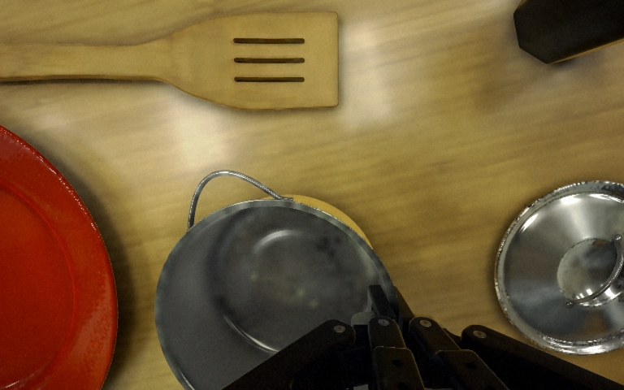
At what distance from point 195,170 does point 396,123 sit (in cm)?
14.0

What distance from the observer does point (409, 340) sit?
11.8 centimetres

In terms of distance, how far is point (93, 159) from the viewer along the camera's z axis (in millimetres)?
199

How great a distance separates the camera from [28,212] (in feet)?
0.66

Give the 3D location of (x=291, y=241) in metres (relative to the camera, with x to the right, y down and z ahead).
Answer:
(-0.014, 0.031, 0.187)

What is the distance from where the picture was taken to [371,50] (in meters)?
0.18

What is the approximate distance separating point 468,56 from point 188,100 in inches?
7.28

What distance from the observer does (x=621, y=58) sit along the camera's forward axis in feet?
0.59

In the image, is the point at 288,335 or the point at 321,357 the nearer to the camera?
the point at 321,357

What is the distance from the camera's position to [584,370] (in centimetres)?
8.8

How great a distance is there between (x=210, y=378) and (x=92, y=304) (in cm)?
10.0

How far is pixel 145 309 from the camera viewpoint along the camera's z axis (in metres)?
0.21

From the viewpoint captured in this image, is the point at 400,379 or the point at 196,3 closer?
the point at 400,379

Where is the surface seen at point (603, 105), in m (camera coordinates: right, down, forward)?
(0.186, -0.057, 0.182)

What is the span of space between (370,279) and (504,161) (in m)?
0.12

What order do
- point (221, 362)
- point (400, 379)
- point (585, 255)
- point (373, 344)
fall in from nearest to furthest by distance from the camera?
1. point (400, 379)
2. point (373, 344)
3. point (221, 362)
4. point (585, 255)

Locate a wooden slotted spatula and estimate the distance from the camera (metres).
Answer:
(197, 53), 0.181 metres

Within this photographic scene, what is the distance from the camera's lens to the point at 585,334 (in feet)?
0.64
